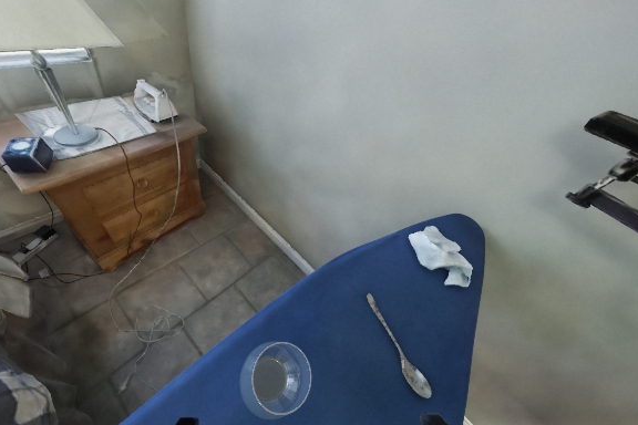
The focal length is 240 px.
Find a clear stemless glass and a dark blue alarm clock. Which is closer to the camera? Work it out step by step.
Clear stemless glass: pixel (273, 369), depth ≈ 36.8 cm
Dark blue alarm clock: pixel (17, 152), depth ≈ 73.1 cm
Compare the depths: 36.8 < 73.1
Closer: clear stemless glass
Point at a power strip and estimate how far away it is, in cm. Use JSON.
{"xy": [23, 255], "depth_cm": 119.6}
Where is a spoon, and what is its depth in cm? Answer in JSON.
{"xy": [414, 382], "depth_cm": 40.4}
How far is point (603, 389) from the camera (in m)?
0.674
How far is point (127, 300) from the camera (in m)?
1.192
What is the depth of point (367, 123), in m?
0.795
